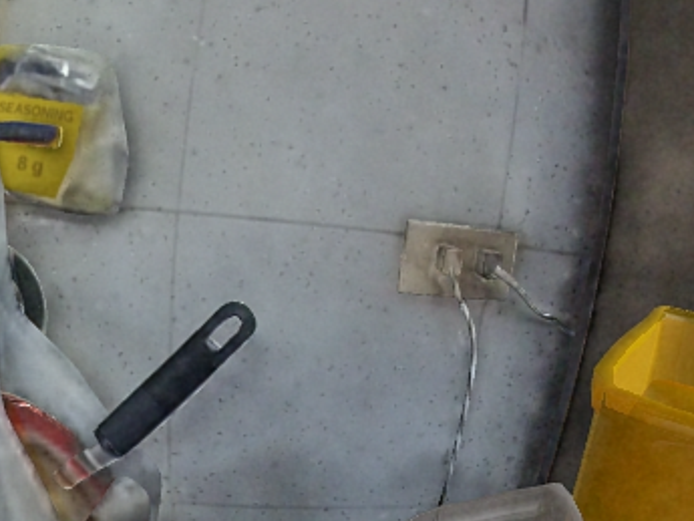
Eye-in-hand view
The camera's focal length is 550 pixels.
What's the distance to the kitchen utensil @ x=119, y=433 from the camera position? 14 in.
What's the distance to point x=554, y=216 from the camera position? 21 in.
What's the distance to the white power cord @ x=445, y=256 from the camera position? 19 in.
